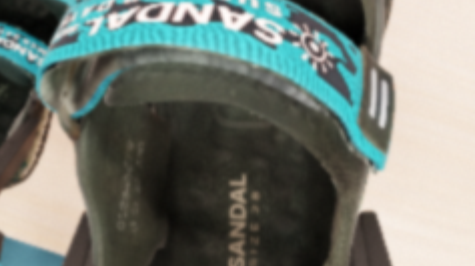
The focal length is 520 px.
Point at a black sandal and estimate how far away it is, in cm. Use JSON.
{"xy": [201, 15], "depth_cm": 8.0}
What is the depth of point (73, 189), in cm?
42.1
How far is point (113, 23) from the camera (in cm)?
8.3
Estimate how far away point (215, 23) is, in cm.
8.0
